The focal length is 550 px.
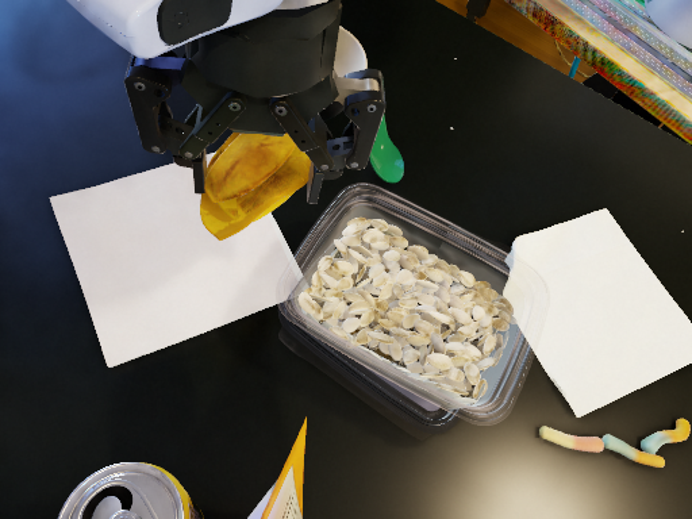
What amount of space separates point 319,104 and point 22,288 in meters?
0.29

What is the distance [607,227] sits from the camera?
0.55 m

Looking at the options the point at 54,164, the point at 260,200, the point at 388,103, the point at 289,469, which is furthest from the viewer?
the point at 388,103

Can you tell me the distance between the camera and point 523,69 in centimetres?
65.7

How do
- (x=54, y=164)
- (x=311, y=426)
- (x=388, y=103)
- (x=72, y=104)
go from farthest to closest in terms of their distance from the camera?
(x=388, y=103) > (x=72, y=104) > (x=54, y=164) > (x=311, y=426)

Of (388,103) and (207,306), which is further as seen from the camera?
(388,103)

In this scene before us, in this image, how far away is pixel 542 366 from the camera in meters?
0.47

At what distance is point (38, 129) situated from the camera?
1.660 feet

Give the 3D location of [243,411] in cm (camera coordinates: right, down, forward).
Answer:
(-7.7, 11.4, 41.1)

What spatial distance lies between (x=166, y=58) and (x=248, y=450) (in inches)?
10.60

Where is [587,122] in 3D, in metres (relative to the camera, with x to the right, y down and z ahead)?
(0.278, -0.158, 0.629)

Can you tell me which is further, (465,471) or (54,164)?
(54,164)

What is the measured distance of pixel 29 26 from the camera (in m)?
0.57

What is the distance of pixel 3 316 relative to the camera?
41.7 centimetres

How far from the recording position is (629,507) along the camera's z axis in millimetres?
422

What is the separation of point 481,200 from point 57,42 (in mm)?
462

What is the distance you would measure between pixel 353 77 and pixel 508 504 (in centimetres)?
32.5

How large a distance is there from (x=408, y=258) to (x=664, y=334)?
259mm

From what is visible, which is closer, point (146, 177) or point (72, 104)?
point (146, 177)

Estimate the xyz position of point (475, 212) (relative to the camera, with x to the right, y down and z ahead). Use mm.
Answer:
(127, -46, 539)

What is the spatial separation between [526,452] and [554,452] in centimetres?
2.4

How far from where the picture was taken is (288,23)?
9.20 inches

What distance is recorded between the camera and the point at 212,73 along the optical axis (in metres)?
0.26
